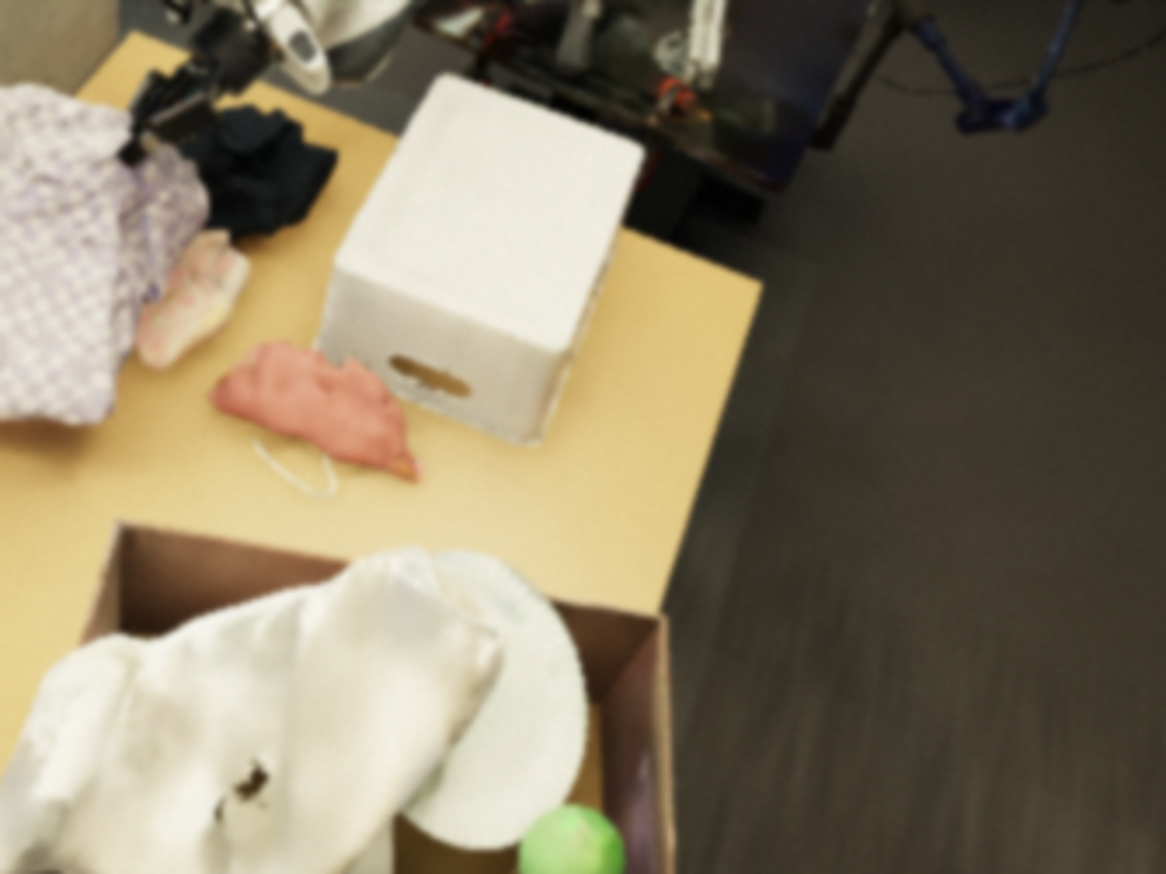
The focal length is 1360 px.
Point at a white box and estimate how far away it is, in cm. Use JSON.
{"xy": [457, 214], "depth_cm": 154.5}
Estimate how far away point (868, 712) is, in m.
2.290
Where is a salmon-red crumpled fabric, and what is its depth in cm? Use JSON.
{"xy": [367, 423], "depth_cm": 147.4}
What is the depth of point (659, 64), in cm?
183.5
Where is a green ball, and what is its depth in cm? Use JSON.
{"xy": [551, 858], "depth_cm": 98.7}
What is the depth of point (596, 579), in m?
1.473
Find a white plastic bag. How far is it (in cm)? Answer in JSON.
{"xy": [140, 806], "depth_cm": 94.2}
